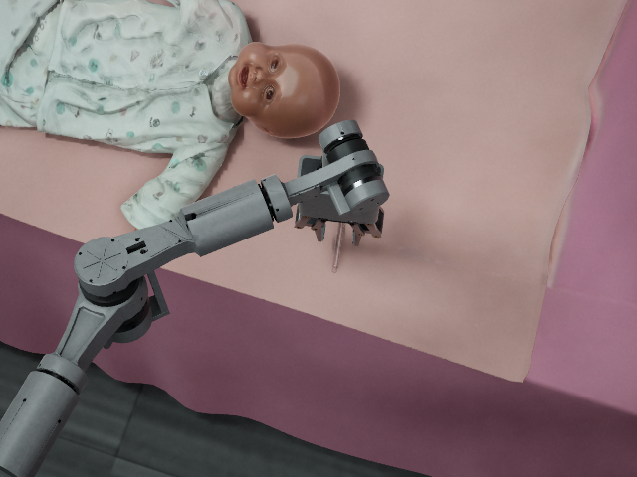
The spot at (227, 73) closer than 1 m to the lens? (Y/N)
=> N
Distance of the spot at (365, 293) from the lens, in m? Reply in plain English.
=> It's roughly 2.53 m from the lens.
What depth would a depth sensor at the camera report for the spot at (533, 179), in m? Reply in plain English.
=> About 2.57 m.
